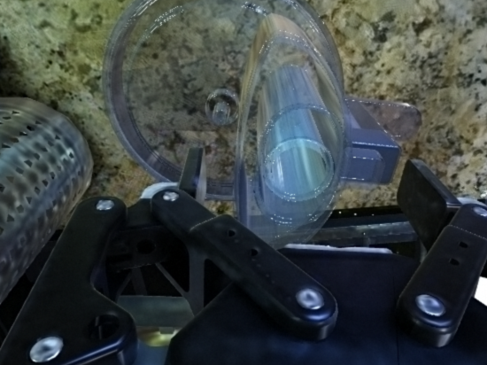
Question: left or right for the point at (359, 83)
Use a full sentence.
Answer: The lateral correction needed for the point at (359, 83) is to the right.

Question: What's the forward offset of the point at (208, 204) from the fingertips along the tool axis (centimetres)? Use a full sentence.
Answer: The fingertips would draw level with the point at (208, 204) after a forward move of 17.7 centimetres.

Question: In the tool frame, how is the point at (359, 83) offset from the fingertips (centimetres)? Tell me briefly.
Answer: Shift 7.4 centimetres right, 1.1 centimetres down and 17.5 centimetres forward.

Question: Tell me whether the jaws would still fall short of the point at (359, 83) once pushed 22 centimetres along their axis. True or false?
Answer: false

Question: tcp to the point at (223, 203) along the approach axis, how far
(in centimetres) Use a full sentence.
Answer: The forward distance from the fingertips along the gripper's axis to the point at (223, 203) is 17.7 centimetres.

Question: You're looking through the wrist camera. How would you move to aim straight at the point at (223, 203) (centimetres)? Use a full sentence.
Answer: In its own frame, the gripper should go toward the point at (223, 203) by 5.4 centimetres left and 14.0 centimetres down.

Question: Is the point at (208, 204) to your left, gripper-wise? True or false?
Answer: true

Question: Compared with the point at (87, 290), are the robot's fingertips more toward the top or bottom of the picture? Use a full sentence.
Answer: The robot's fingertips are nearer the top of the picture than the point at (87, 290).

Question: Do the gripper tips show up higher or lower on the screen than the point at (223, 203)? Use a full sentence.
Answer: In the picture, the gripper tips appear higher than the point at (223, 203).

